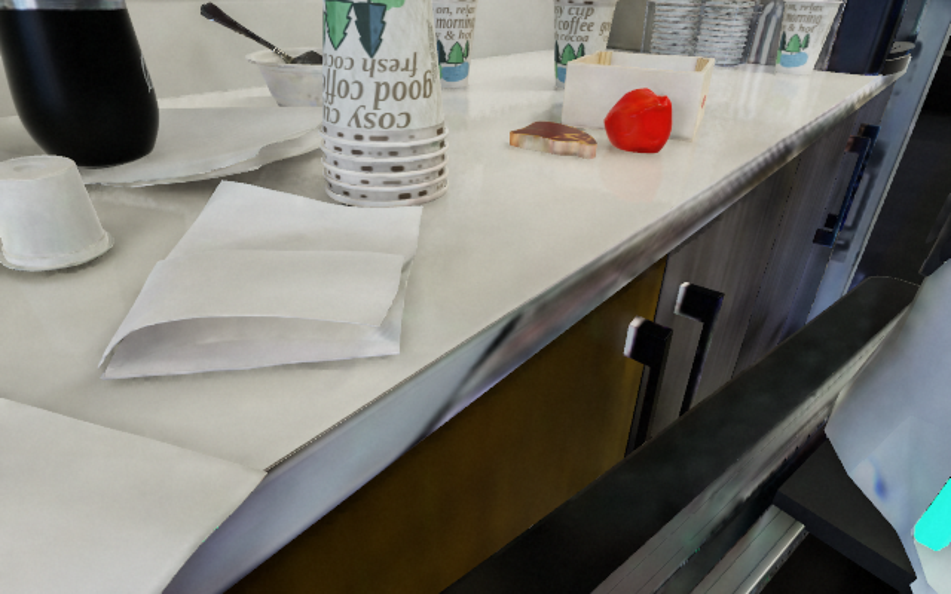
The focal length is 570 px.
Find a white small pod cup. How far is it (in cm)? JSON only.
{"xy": [69, 222], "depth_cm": 28.3}
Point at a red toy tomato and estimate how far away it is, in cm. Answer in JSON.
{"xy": [627, 121], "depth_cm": 50.1}
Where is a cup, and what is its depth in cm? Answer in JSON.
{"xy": [358, 181], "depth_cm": 37.3}
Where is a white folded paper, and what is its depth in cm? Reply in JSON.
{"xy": [342, 300], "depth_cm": 22.0}
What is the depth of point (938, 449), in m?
0.209
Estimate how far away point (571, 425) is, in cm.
41.6
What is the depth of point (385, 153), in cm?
36.1
